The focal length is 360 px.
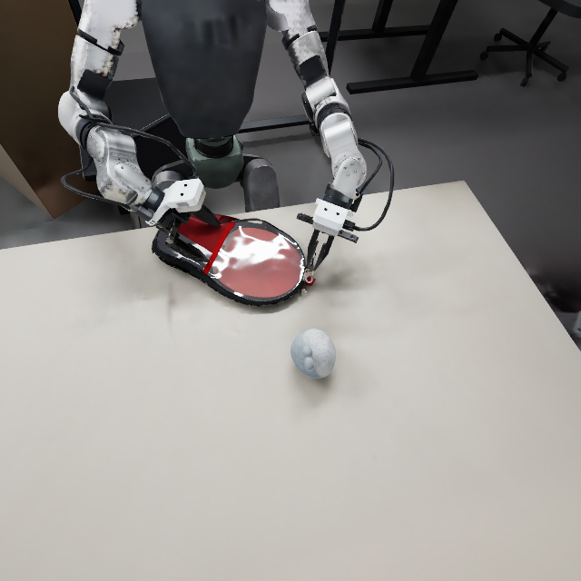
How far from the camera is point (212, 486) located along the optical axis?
507mm

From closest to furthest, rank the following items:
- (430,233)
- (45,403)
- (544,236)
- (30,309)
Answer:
(45,403) < (30,309) < (430,233) < (544,236)

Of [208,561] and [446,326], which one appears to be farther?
[446,326]

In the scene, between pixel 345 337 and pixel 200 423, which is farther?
pixel 345 337

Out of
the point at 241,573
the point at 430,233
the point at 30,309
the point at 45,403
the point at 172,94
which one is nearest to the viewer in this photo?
the point at 241,573

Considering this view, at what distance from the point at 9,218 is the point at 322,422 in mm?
1719

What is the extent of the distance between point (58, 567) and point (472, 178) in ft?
7.541

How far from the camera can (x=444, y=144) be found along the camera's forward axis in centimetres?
216.7

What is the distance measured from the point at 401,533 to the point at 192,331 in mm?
433

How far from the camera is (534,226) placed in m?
1.921

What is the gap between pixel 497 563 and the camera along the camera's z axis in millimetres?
501

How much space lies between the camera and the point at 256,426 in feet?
1.808

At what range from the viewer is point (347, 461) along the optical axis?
21.32 inches

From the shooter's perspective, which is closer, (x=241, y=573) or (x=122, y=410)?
(x=241, y=573)

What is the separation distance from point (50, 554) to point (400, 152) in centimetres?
219.6

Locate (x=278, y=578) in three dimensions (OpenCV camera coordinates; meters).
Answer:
(-0.016, 0.372, 0.465)

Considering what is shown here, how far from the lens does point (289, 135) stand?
6.724ft

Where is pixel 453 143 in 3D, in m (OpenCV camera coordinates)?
(0.986, -0.887, 2.181)

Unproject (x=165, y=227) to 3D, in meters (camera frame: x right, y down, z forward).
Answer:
(-0.207, -0.105, 0.599)

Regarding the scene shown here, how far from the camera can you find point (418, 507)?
0.523 m

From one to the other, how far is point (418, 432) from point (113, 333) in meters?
0.520

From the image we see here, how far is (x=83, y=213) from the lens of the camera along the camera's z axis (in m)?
1.637

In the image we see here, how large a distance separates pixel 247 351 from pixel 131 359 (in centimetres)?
18.5
